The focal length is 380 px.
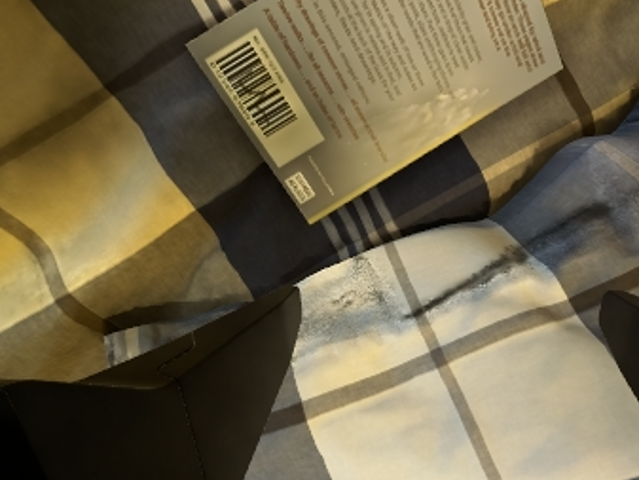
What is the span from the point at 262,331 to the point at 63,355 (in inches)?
7.83

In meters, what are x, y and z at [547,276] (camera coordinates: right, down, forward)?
(0.117, 0.018, 0.178)

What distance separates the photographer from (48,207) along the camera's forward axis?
0.722 feet

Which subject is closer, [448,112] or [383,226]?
[448,112]

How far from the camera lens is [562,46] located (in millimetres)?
217

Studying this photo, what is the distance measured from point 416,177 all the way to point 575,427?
0.154m

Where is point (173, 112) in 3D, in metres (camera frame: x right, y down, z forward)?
(-0.072, -0.066, 0.215)

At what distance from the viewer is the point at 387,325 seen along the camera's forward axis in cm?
20.2

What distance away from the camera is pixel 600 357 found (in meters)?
0.157

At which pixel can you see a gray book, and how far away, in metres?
[328, 40], 0.196 metres

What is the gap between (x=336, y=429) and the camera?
18.7 centimetres

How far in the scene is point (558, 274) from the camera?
6.88 inches

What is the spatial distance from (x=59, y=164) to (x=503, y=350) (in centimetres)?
23.9

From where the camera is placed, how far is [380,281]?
0.705 feet

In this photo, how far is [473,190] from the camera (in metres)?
0.222

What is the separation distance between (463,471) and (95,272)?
0.209 metres

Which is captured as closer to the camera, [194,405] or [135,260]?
[194,405]
